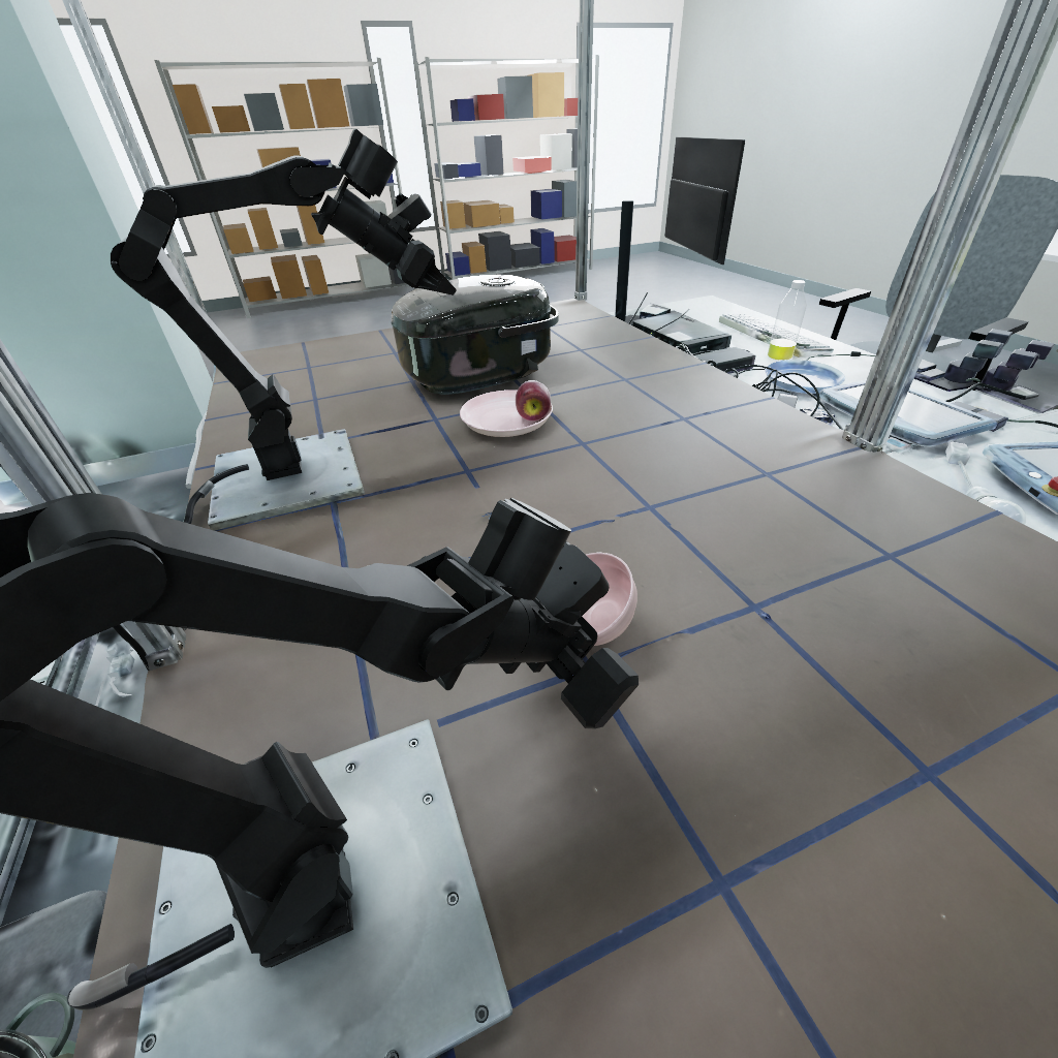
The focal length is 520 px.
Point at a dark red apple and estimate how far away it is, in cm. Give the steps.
Location: (533, 394)
Edge pixels: (533, 380), (533, 420)
Size in pixels = 420 - 380 = 40 px
Actual size ≈ 8.1 cm
Depth = focal length · actual size / size in pixels = 520 · 8.1 / 40 = 105.3 cm
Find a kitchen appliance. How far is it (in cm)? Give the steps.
Location: (437, 333)
Edge pixels: (396, 348), (558, 315)
Size in pixels = √((558 - 396)² + (348 - 315)²) = 165 px
Actual size ≈ 38.4 cm
Depth = focal length · actual size / size in pixels = 520 · 38.4 / 165 = 121.0 cm
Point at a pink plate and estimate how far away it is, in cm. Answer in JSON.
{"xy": [499, 417], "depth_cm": 113.0}
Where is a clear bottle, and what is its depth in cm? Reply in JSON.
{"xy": [791, 329], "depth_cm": 149.5}
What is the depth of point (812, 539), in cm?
77.8
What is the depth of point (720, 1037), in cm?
36.3
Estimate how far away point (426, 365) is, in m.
1.159
